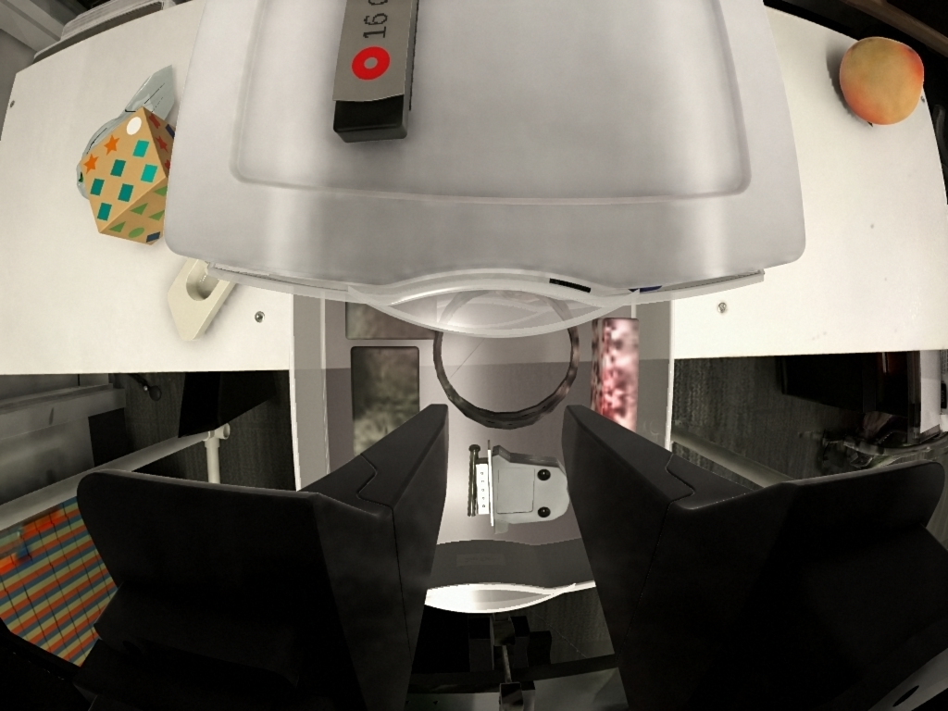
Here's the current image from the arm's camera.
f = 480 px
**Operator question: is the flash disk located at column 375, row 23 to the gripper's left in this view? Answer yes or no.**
Yes

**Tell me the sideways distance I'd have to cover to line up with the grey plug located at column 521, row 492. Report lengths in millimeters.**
14 mm to the right

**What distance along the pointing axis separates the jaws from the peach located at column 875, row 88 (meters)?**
0.191 m

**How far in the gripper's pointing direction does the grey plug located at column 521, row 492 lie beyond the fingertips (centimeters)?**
7.5 cm

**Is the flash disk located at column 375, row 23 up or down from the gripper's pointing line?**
Up

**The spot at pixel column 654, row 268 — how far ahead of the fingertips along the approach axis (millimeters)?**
13 mm

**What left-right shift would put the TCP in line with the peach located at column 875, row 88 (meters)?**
0.301 m to the right

